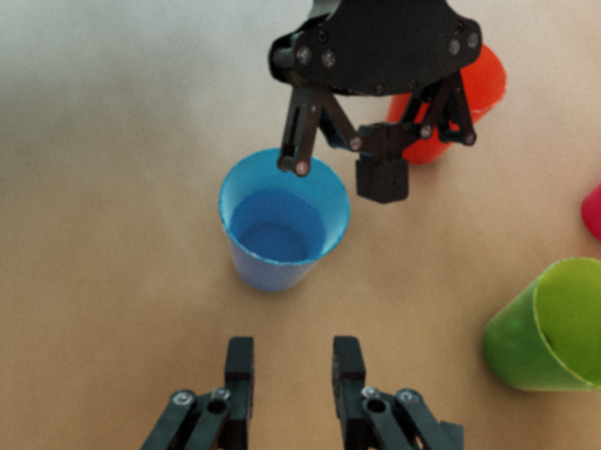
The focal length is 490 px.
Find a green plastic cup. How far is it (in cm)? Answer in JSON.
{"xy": [538, 348], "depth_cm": 27.0}
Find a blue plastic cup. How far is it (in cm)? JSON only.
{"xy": [311, 213], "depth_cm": 32.2}
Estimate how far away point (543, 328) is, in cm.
35.0
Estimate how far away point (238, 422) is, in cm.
13.2
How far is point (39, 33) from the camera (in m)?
0.414
